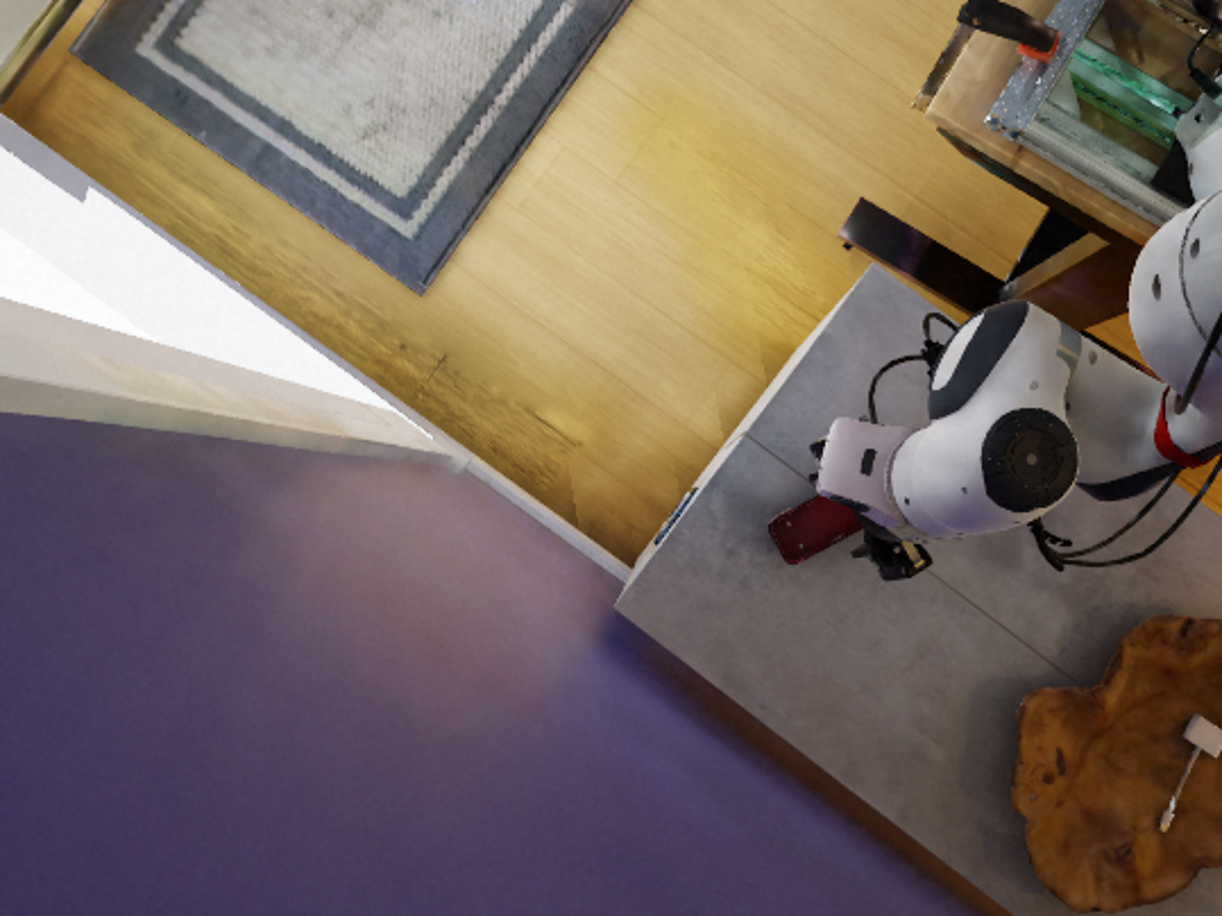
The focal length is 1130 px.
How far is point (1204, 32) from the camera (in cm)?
109.3
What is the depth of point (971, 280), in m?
1.811
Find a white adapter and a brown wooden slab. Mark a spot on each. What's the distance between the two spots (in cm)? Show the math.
White adapter: pixel (1200, 731), depth ~ 110.7 cm
Brown wooden slab: pixel (1107, 738), depth ~ 111.7 cm
Gap across the image ~ 8.7 cm
Depth gap = 111.7 - 110.7 = 1.0 cm
Distance = sqrt(gap across the image**2 + depth gap**2) = sqrt(8.7**2 + 1.0**2) = 8.8 cm
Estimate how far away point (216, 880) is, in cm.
33.6
